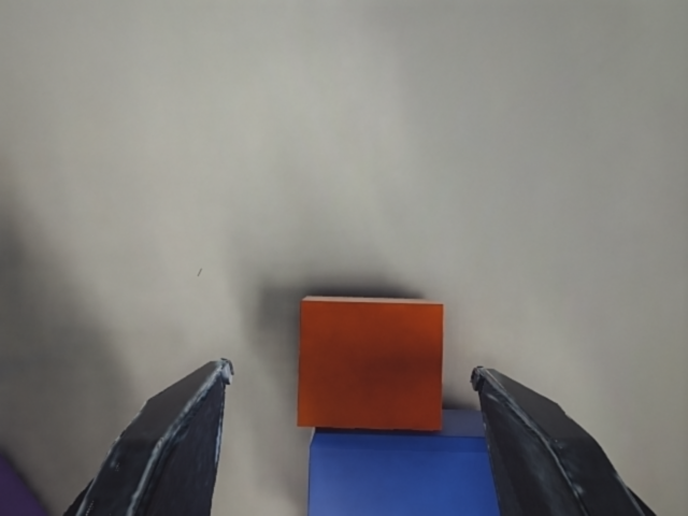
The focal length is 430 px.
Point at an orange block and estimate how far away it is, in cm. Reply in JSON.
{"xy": [402, 346], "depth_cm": 9.5}
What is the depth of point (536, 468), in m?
0.062
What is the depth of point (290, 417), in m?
0.111
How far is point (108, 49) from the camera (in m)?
0.109
